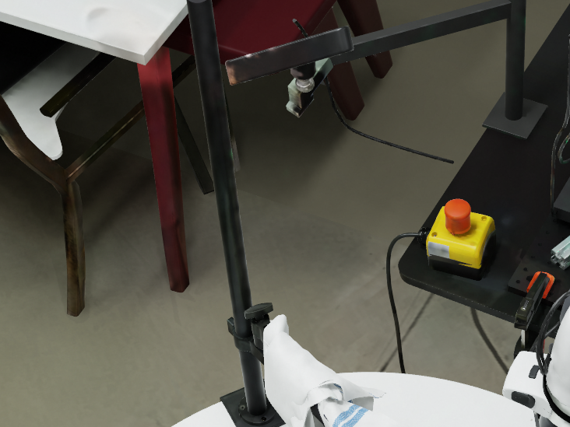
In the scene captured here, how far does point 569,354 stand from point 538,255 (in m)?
0.497

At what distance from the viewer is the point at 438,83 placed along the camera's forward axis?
3.776 meters

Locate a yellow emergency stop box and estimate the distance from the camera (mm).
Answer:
(469,250), 2294 mm

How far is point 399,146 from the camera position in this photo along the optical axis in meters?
2.542

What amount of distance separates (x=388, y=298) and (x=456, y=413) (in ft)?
3.458

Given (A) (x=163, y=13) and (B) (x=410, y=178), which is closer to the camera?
(A) (x=163, y=13)

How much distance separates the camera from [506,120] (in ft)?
8.299

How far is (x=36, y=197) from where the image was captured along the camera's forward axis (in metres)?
3.634

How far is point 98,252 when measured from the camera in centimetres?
351.0

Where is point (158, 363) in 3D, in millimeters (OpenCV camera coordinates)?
(-254, 302, 3297)

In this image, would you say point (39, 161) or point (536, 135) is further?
point (39, 161)

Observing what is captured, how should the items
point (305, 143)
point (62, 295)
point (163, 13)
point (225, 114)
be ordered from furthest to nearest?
point (305, 143) → point (62, 295) → point (163, 13) → point (225, 114)

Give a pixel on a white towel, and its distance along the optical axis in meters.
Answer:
(308, 383), 2.052 meters

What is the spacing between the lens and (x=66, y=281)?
11.362 feet

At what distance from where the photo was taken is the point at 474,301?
2.301 metres

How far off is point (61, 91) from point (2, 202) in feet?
2.203

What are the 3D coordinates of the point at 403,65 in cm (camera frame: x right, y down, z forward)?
(27.7, -34.5, 382.5)

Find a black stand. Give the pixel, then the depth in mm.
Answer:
(200, 7), 1771 mm

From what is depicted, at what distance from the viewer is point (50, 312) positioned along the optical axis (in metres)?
3.410

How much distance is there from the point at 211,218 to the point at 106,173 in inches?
11.22
